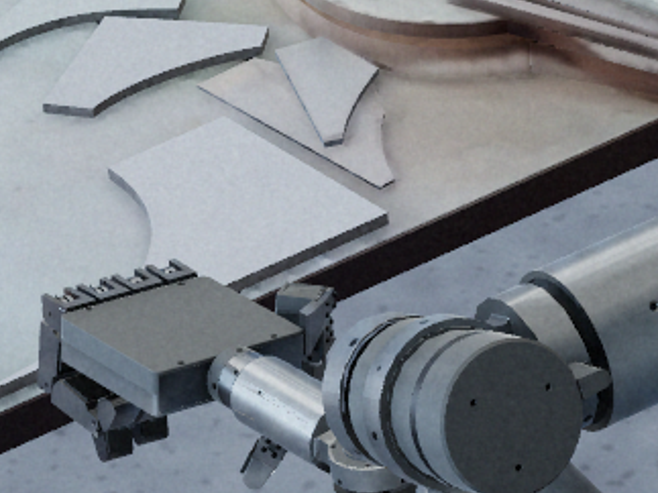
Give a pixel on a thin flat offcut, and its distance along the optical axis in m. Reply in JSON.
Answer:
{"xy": [253, 80], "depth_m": 3.695}

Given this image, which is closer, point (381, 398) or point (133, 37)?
point (381, 398)

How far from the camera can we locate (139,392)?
2.934 metres

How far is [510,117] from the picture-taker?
3.630m

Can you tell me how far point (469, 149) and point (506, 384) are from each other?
112.1cm

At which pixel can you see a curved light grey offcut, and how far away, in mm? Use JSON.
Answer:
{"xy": [237, 204], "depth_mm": 3533}

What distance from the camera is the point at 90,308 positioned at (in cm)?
301.1

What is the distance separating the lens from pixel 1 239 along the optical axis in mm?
3540

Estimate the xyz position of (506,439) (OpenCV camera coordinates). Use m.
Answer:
(0.101, 0.109, 2.488)

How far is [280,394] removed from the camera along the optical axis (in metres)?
2.877

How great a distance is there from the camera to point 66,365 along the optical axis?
9.951 feet

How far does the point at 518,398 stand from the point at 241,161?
1118 mm

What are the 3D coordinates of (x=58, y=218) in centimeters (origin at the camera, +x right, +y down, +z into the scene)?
(-22.1, -2.2, 355.7)

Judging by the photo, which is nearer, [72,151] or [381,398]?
[381,398]

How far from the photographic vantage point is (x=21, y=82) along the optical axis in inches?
146.66

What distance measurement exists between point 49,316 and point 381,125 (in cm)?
66.8

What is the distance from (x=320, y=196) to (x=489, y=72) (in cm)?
22.7

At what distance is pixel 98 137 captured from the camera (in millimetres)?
3649

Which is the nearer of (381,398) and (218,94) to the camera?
(381,398)
